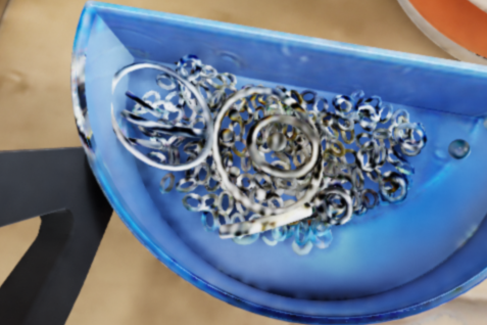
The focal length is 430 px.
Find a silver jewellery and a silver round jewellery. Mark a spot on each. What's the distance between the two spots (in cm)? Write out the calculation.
Silver jewellery: pixel (305, 128), depth ≈ 9.3 cm
Silver round jewellery: pixel (178, 131), depth ≈ 9.4 cm
Difference across the image ≈ 2.8 cm
Depth difference = 9.4 - 9.3 = 0.1 cm
Total distance = sqrt(difference across the image^2 + depth difference^2) = sqrt(2.8^2 + 0.1^2) = 2.8 cm
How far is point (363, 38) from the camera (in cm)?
15.5
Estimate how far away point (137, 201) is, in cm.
8.4
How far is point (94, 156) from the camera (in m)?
0.076
